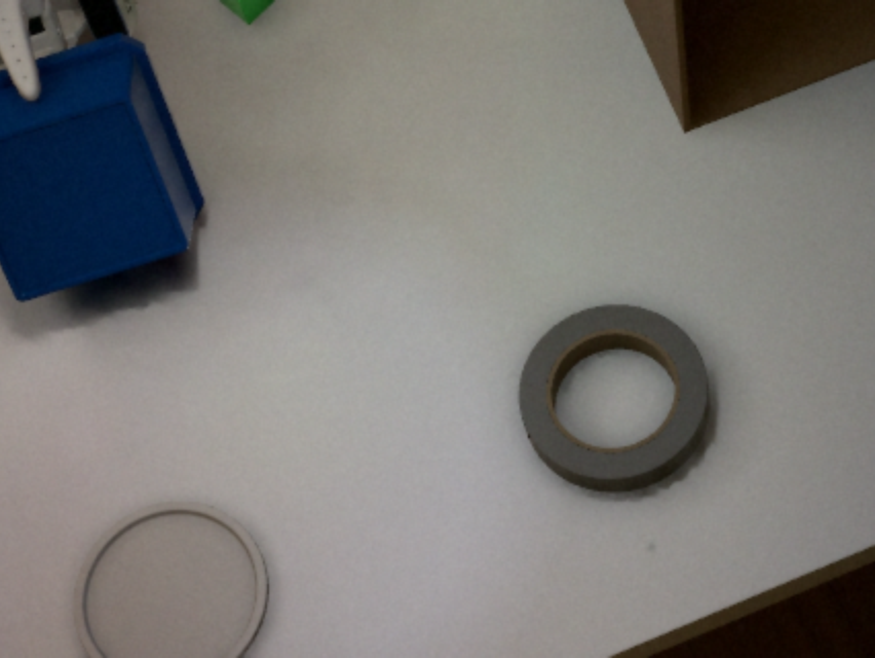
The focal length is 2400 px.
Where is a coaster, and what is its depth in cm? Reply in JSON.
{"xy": [222, 587], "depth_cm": 120.6}
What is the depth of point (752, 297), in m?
1.233
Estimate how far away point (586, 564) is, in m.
1.185
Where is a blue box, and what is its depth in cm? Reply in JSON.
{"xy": [109, 188], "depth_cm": 121.8}
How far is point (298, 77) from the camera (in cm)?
132.9
